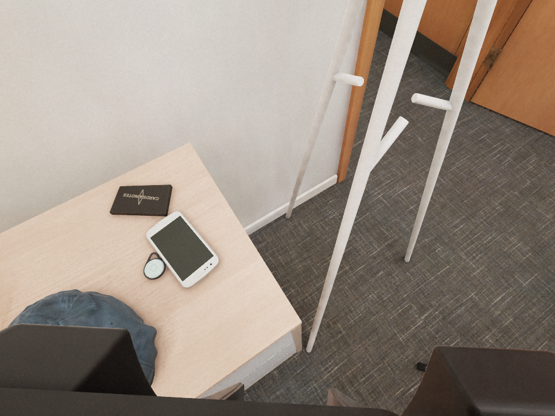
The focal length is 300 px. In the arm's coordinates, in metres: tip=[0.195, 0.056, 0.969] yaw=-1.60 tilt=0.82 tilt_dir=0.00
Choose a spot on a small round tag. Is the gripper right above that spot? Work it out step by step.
Small round tag: at (158, 269)
Where the gripper would land: (300, 374)
Error right in the picture ≈ -0.220 m
Error up in the picture ≈ 0.136 m
Picture right, in the arm's axes = (cos(yaw), sin(yaw)) = (cos(-1.60), sin(-1.60)) = (-0.029, -1.000)
Picture up, in the arm's axes = (-sin(yaw), cos(yaw)) = (1.000, -0.029)
Move = error right * picture right + error up * picture up = -0.220 * (-0.029, -1.000) + 0.136 * (1.000, -0.029) = (0.142, 0.216) m
Goal = tip + move = (0.195, 0.056) + (0.142, 0.216) = (0.337, 0.272) m
Length of the move = sqrt(0.142^2 + 0.216^2) = 0.258 m
Lined up (within 0.02 m)? 0.258 >= 0.02, so no
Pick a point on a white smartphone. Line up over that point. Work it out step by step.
White smartphone: at (191, 254)
Where the gripper would land: (300, 374)
Error right in the picture ≈ -0.174 m
Error up in the picture ≈ 0.160 m
Picture right, in the arm's axes = (cos(yaw), sin(yaw)) = (cos(-1.60), sin(-1.60)) = (-0.029, -1.000)
Picture up, in the arm's axes = (-sin(yaw), cos(yaw)) = (1.000, -0.029)
Move = error right * picture right + error up * picture up = -0.174 * (-0.029, -1.000) + 0.160 * (1.000, -0.029) = (0.165, 0.169) m
Goal = tip + move = (0.195, 0.056) + (0.165, 0.169) = (0.360, 0.225) m
Length of the move = sqrt(0.165^2 + 0.169^2) = 0.236 m
Already lined up (within 0.02 m)? 0.236 >= 0.02, so no
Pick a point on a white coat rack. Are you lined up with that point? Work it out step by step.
White coat rack: at (385, 96)
Where the gripper would land: (300, 374)
Error right in the picture ≈ 0.083 m
Error up in the picture ≈ 0.252 m
Picture right, in the arm's axes = (cos(yaw), sin(yaw)) = (cos(-1.60), sin(-1.60)) = (-0.029, -1.000)
Picture up, in the arm's axes = (-sin(yaw), cos(yaw)) = (1.000, -0.029)
Move = error right * picture right + error up * picture up = 0.083 * (-0.029, -1.000) + 0.252 * (1.000, -0.029) = (0.250, -0.090) m
Goal = tip + move = (0.195, 0.056) + (0.250, -0.090) = (0.445, -0.034) m
Length of the move = sqrt(0.250^2 + (-0.090)^2) = 0.266 m
Lined up (within 0.02 m)? 0.266 >= 0.02, so no
